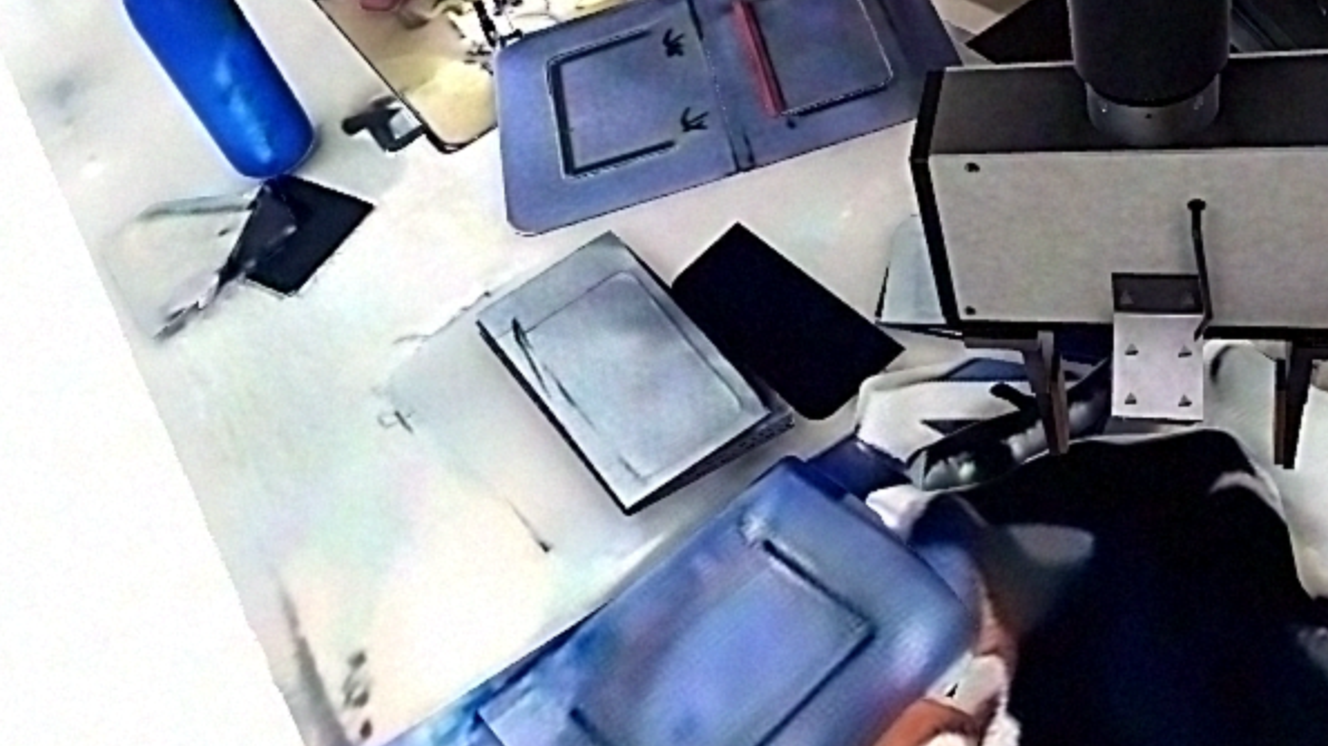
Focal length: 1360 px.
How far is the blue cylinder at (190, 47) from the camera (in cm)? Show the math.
True size ≈ 6.0 cm
Endpoints: (162, 66), (243, 13)
Size in pixels = √((243 - 162)² + (66 - 13)²) = 97 px
Distance from the camera = focal length · true size / size in pixels = 1360 · 6.0 / 97 = 84.1 cm
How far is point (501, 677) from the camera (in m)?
0.62
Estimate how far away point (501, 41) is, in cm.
94.9
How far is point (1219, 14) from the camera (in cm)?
36.6
